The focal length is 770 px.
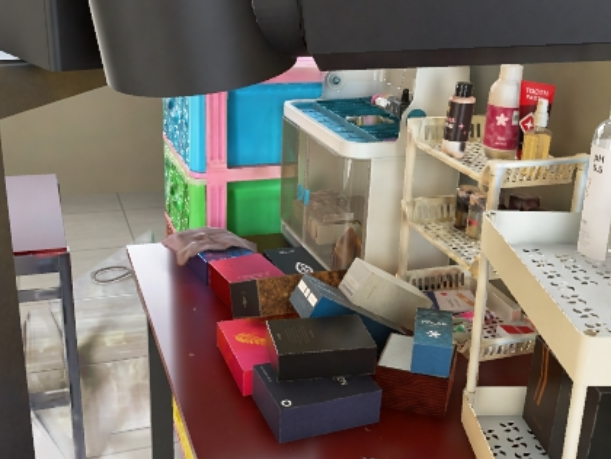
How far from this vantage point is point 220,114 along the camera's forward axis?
5.379ft

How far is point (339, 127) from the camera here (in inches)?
59.20

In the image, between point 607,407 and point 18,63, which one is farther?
point 607,407

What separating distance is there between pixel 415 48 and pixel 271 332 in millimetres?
741

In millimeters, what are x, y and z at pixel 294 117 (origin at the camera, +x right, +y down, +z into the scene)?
(-21, -228, 1565)

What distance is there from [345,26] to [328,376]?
736 millimetres

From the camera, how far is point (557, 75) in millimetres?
1172

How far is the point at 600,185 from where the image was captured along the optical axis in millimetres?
903

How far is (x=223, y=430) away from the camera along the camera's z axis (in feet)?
3.439

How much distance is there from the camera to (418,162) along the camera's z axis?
1379 mm

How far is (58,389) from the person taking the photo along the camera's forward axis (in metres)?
2.388

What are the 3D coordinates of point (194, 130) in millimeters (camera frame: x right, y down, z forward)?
(-235, -210, 1640)

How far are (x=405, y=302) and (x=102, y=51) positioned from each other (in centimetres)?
87.4

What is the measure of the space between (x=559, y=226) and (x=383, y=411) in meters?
0.363

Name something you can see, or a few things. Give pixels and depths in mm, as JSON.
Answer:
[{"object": "dark grey box", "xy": [284, 346], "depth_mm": 1074}, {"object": "navy blue box", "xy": [301, 405], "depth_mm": 1016}, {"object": "black capped bottle", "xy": [453, 146], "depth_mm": 1195}]

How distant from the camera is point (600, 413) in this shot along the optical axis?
874 mm
